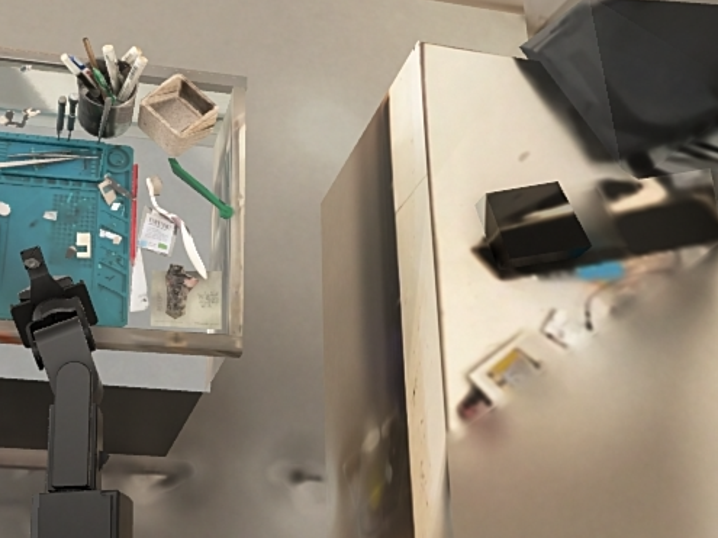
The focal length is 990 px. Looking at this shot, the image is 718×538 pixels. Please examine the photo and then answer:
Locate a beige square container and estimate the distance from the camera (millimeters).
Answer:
(176, 115), 1579 millimeters

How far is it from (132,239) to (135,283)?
0.227 feet

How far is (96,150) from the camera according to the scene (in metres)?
1.522

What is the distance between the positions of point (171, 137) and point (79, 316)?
1.304 feet

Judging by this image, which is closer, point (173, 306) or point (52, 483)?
point (52, 483)

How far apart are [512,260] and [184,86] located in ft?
2.083

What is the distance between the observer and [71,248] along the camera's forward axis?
4.733ft

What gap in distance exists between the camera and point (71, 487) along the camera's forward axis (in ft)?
3.662

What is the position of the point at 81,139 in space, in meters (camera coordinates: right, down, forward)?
(-0.432, -0.202, 1.513)

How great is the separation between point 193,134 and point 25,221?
291 mm

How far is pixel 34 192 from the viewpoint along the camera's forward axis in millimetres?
1462

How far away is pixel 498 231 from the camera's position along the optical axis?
5.755 ft

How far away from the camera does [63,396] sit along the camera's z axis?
115.0 centimetres

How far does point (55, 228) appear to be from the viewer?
1.450m

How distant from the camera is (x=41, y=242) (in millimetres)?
1434

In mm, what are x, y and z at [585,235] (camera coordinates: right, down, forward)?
(399, -60, 1801)

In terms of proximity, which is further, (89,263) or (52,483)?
(89,263)
